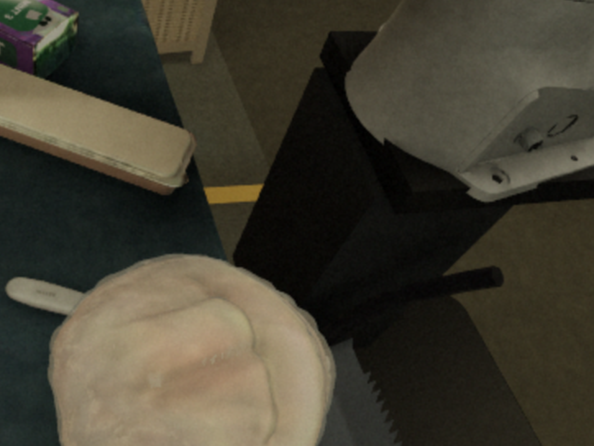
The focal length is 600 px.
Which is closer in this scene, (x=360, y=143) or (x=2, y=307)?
(x=2, y=307)

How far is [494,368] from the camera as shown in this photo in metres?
1.09

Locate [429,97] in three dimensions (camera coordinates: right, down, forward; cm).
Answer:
(8.7, -8.7, 42.3)

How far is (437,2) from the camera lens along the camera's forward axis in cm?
39.2

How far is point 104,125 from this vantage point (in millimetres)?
378

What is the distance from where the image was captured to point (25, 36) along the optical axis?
388 mm

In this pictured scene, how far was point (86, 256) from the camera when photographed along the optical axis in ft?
1.15

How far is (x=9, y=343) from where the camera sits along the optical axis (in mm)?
307

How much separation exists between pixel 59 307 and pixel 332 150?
0.27m

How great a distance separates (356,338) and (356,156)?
12.27 inches

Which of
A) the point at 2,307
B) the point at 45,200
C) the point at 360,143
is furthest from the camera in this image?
the point at 360,143

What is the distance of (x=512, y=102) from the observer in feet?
1.32

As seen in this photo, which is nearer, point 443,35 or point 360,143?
point 443,35

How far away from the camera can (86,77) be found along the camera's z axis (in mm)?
430

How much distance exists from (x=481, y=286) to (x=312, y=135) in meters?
0.18

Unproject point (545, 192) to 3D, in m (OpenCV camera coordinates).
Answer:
(0.182, -0.025, 0.490)

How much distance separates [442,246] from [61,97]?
0.35 metres
